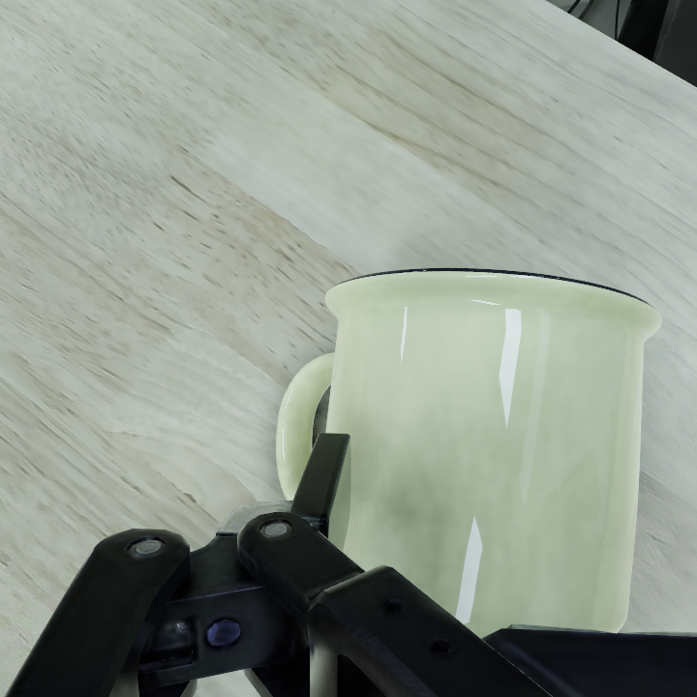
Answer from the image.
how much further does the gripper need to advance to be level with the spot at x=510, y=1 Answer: 16.0 cm
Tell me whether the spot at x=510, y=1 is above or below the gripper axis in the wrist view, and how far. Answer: Up by 12.7 cm
